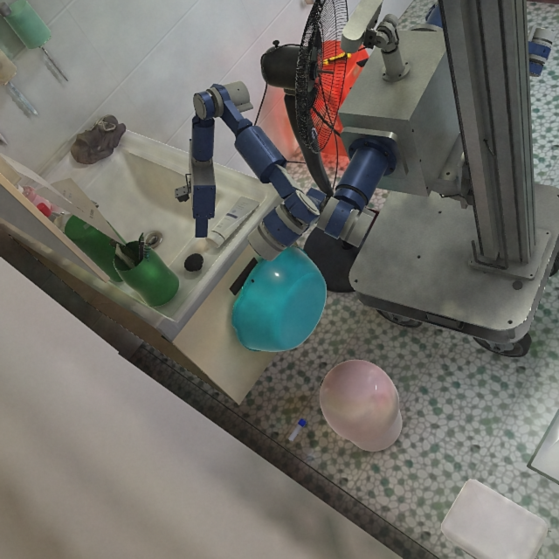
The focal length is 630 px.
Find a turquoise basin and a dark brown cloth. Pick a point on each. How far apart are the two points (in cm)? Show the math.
Turquoise basin: at (282, 300), depth ~ 166.1 cm
Dark brown cloth: at (102, 141), depth ~ 199.3 cm
Difference in the image plane ~ 75.0 cm
Depth difference = 199.3 - 166.1 = 33.2 cm
Straight-line distance = sqrt(difference in the image plane**2 + depth difference**2) = sqrt(75.0**2 + 33.2**2) = 82.0 cm
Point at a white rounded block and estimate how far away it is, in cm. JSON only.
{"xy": [486, 527], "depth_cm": 121.1}
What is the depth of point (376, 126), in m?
1.431
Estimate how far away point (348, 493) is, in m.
2.009
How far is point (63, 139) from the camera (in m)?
2.027
